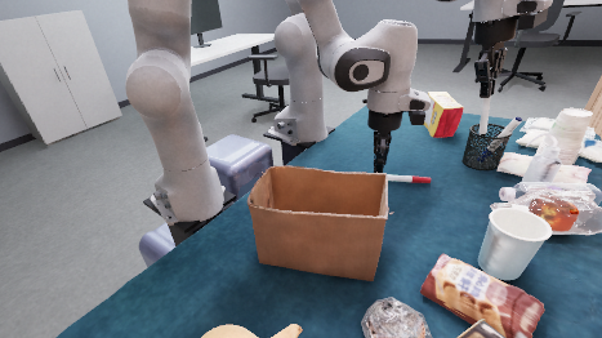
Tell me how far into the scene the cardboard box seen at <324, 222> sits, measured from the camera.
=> I'd say 0.504m.
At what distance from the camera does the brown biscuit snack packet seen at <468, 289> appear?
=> 0.498m, roughly.
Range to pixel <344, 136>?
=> About 1.088m.
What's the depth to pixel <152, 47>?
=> 0.572m from the camera.
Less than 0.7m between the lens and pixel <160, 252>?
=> No
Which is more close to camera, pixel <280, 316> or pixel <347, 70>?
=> Pixel <280, 316>, I think.
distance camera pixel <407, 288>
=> It's 0.551m away.
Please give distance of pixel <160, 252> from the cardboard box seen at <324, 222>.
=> Best guess: 0.853m.
